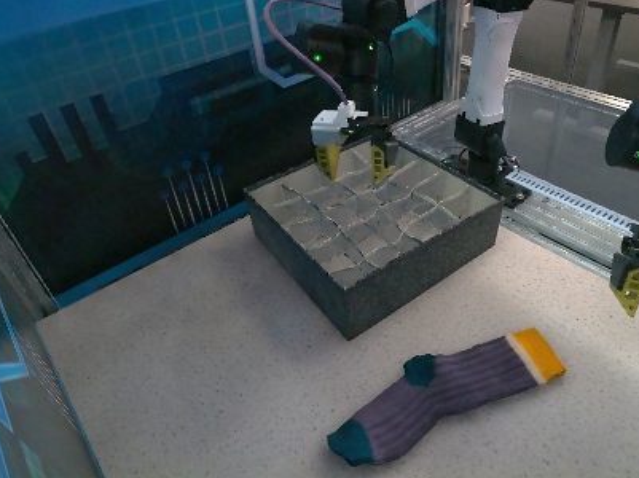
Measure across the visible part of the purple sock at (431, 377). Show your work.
True size ≈ 8.4 cm
Edge pixels: (420, 355), (451, 415)
Size in the image = √((451 − 420)² + (415 − 355)²) = 68 px
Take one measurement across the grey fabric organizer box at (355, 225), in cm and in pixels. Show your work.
True size ≈ 34.1 cm
Edge pixels: (287, 272), (446, 165)
Size in the image = √((446 − 287)² + (272 − 165)²) = 192 px
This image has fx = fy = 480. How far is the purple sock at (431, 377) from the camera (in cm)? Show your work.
Distance = focal length × true size ÷ size in the image = 480 × 8.4 ÷ 68 = 59.3 cm
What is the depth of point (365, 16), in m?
0.64
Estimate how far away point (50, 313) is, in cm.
79.2
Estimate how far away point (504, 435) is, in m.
0.58
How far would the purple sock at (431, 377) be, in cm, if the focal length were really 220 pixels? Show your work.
Distance = focal length × true size ÷ size in the image = 220 × 8.4 ÷ 68 = 27.2 cm
